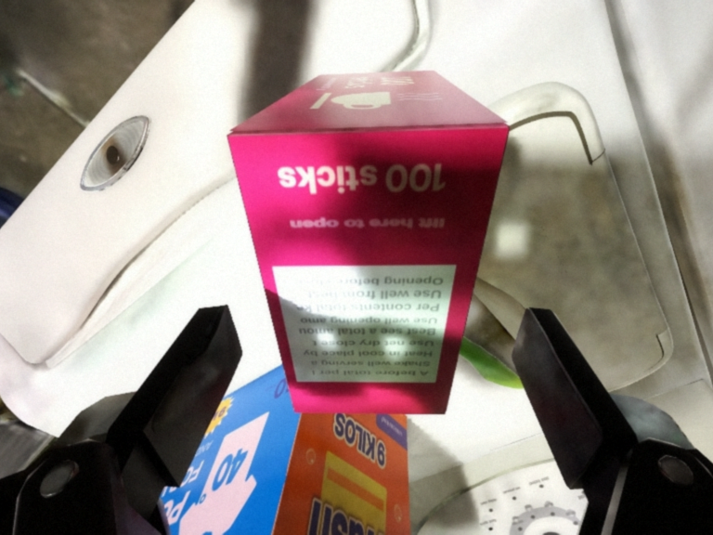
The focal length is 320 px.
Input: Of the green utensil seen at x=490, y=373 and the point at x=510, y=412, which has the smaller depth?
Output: Going with the green utensil seen at x=490, y=373.
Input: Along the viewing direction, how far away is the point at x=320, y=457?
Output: Somewhere near 254 millimetres.
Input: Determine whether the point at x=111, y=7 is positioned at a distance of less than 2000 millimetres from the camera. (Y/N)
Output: Y
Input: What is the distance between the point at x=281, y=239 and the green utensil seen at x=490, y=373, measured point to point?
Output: About 291 millimetres.
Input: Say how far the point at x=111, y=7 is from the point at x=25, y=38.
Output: My estimate is 283 millimetres.
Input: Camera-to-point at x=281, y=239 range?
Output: That's 99 millimetres.
